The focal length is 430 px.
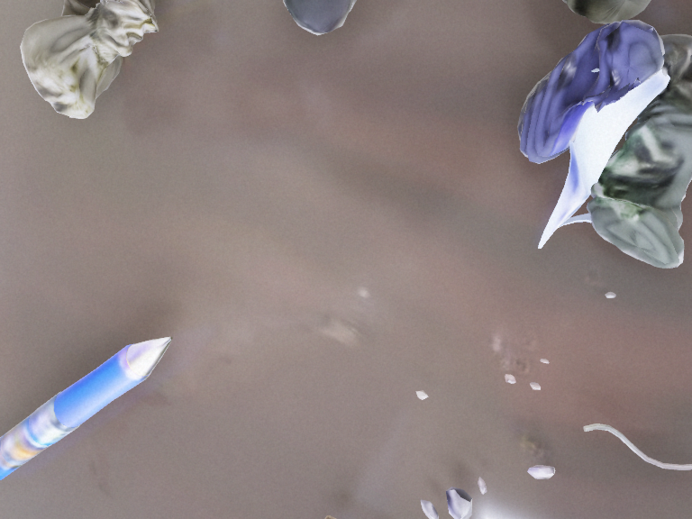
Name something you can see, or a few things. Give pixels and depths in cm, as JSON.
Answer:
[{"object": "blue pen", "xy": [30, 434], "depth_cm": 16.2}, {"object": "white thread", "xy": [639, 452], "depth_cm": 9.9}]

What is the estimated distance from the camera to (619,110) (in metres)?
0.09

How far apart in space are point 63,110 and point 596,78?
156 mm

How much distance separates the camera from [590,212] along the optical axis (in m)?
0.10

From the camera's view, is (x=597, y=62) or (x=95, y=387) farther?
(x=95, y=387)

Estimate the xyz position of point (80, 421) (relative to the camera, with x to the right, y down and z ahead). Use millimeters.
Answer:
(-97, 59, 156)

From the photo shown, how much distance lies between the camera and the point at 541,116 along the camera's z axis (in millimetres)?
95

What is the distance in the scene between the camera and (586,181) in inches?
3.65

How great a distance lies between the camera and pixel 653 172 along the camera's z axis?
0.09 metres

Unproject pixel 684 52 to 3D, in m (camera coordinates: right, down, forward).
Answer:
(0.065, -0.040, 0.083)

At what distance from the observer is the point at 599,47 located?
0.08 meters

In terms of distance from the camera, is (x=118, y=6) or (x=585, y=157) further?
(x=118, y=6)

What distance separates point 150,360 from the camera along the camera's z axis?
0.14 m

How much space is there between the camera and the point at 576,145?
0.300 feet

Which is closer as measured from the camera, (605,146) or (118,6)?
(605,146)

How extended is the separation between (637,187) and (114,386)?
162 millimetres
